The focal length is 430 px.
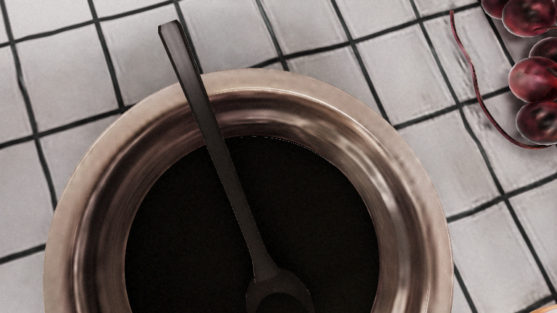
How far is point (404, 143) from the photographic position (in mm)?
155

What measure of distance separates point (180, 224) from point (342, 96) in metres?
0.08

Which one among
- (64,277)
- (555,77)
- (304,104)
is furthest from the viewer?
(555,77)

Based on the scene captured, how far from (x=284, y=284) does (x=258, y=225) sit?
0.03m

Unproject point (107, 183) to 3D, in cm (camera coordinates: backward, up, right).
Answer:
(-14.6, -0.9, -5.9)

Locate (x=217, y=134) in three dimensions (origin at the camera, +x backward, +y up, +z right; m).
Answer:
(-0.151, 0.008, -0.022)

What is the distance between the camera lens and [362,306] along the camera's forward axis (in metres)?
0.17

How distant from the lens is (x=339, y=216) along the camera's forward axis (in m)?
0.18

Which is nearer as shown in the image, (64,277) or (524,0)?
(64,277)

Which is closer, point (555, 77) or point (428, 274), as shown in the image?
point (428, 274)

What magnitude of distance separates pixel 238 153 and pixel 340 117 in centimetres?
4.9

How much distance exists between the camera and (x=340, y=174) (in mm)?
183

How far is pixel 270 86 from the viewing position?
15.5cm

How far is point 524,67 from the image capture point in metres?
0.19

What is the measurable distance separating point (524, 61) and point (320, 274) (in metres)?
0.14

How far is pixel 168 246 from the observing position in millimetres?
170

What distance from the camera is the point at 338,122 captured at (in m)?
0.16
